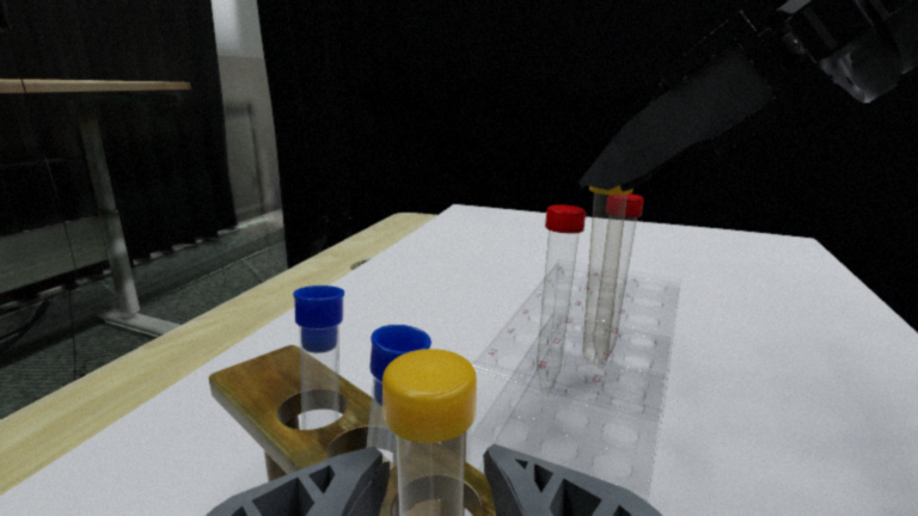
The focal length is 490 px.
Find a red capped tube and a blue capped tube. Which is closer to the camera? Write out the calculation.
Red capped tube: pixel (557, 246), depth ≈ 26.5 cm
Blue capped tube: pixel (323, 387), depth ≈ 16.3 cm
Depths: 16.3 < 26.5
Answer: blue capped tube
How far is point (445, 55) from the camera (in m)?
1.500
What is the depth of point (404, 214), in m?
0.813
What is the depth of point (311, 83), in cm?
152.6
